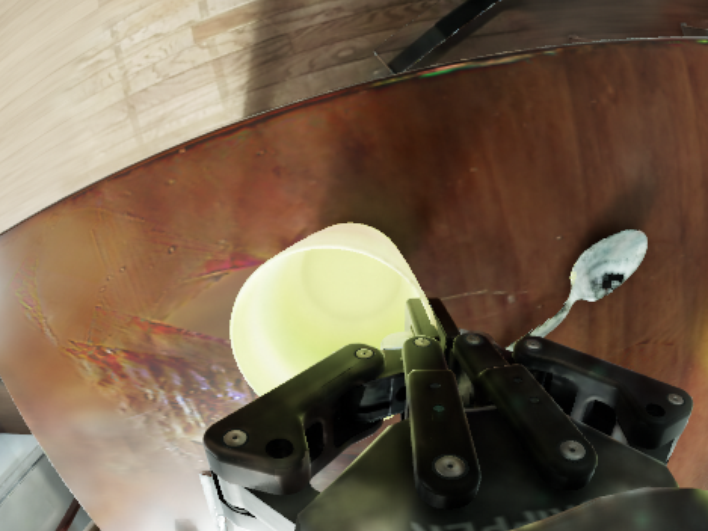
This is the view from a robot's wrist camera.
Which of the silver spoon at pixel <592, 269> and the point at <272, 91> is the camera farther from?
Answer:
point at <272, 91>
what depth is the point at <41, 510> at
Measure in mm. Leave out the unit.
Answer:
1148
Which is farther out, the point at <358, 61> or the point at <606, 100>?
Answer:
point at <358, 61>
How far back from the lens is the point at <103, 450>? Measure in mm. Leave out the unit.
Answer:
308
Estimate how far from the lens the point at <145, 42> is. Measure in mm. Leave out the unit.
Answer:
906
Could you estimate how far the point at <467, 201> is from the camera? Measure in mm. Leave out the unit.
Answer:
218
